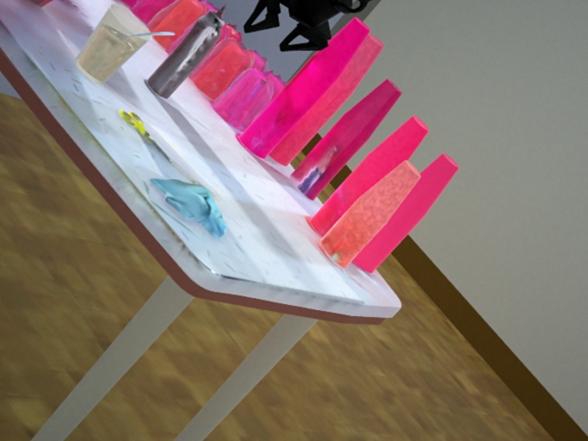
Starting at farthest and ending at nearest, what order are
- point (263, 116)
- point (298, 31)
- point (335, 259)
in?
point (263, 116) → point (335, 259) → point (298, 31)

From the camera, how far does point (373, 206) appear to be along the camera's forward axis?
2.675 meters

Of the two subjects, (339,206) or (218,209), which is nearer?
(218,209)

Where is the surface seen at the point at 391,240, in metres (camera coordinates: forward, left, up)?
(2.788, -0.195, -0.041)

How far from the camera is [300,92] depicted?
2866 millimetres

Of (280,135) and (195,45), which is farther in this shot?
(280,135)

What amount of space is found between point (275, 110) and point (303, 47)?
1.876ft

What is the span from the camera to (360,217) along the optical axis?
8.800 ft

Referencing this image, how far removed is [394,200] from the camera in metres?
2.673

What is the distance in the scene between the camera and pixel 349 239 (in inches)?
106.05

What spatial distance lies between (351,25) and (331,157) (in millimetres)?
274

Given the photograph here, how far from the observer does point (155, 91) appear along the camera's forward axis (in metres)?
2.761

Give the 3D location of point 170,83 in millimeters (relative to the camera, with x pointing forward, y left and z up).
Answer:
(2754, 244, 272)

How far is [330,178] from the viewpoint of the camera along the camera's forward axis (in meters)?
2.923

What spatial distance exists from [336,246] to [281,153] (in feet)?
1.170

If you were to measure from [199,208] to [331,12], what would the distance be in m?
0.400

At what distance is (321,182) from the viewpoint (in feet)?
9.565
